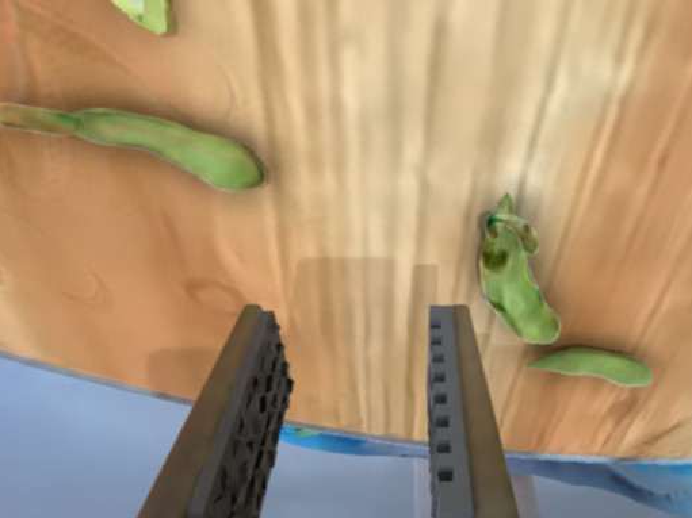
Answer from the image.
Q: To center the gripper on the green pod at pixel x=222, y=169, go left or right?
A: Left.
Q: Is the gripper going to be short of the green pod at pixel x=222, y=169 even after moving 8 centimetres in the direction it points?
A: Nope.
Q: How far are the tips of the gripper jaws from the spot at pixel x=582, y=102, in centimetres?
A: ~7.9 centimetres.
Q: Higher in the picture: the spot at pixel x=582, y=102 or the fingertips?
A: The spot at pixel x=582, y=102.
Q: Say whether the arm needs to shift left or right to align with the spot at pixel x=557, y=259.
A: Right.
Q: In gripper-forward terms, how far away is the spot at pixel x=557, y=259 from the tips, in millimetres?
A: ~50 millimetres.
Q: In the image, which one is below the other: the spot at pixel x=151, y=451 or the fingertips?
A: The spot at pixel x=151, y=451.
